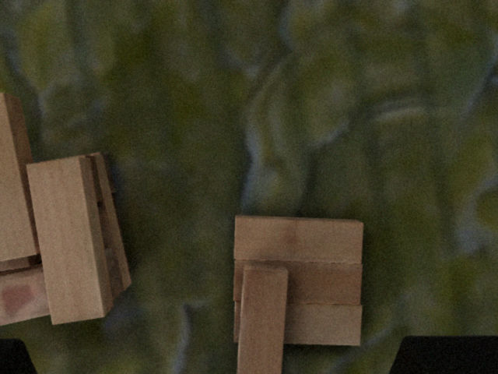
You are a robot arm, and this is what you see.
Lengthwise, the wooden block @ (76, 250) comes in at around 74 mm.
